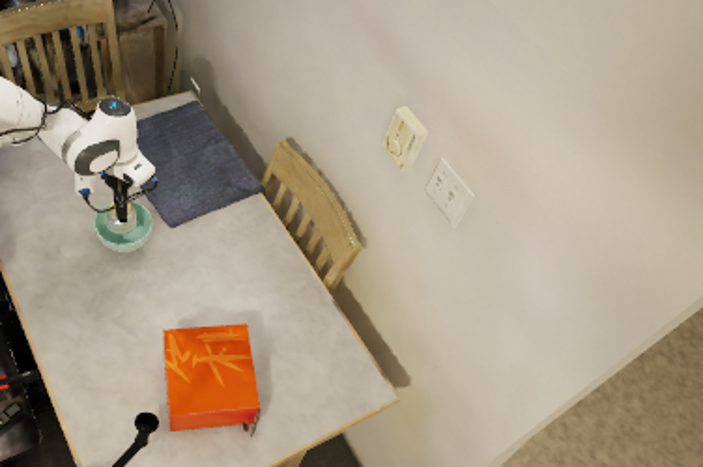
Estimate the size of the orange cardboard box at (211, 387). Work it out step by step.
Physical span ≈ 23.0 cm
Opposite edges: (207, 327), (215, 427)
Span in the image = √((215 − 207)² + (427 − 327)²) = 100 px
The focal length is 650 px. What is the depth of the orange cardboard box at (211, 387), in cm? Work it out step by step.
Distance from the camera = focal length × physical span ÷ span in the image = 650 × 23.0 ÷ 100 = 149.5 cm
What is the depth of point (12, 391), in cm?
151.5
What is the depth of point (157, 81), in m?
2.61
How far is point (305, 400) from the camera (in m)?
1.57
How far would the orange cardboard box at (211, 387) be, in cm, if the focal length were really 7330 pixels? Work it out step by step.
Distance from the camera = focal length × physical span ÷ span in the image = 7330 × 23.0 ÷ 100 = 1685.9 cm
